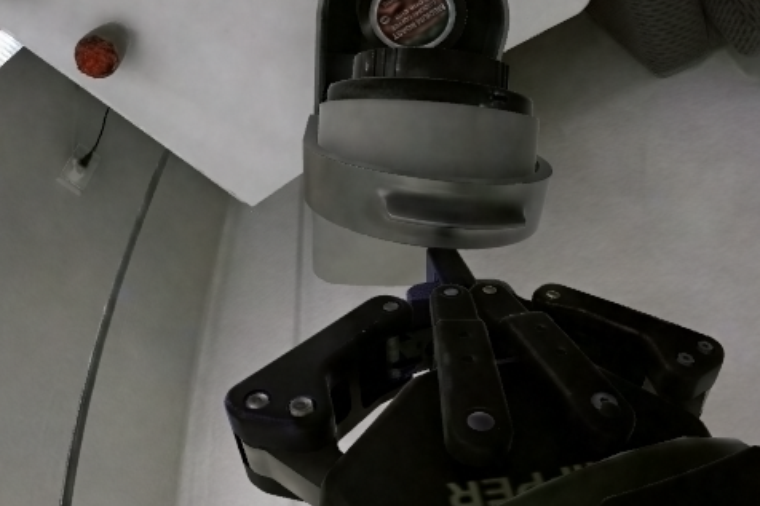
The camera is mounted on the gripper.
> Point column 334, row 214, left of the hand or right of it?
Left!
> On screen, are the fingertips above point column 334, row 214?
No.
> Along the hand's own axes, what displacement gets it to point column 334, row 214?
Go 4 cm to the left, 2 cm up and 1 cm forward.
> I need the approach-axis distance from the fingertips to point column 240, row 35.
Roughly 39 cm ahead of the tips.
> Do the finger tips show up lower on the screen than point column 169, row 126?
Yes.
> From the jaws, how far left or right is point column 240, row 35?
Maybe 16 cm to the left.
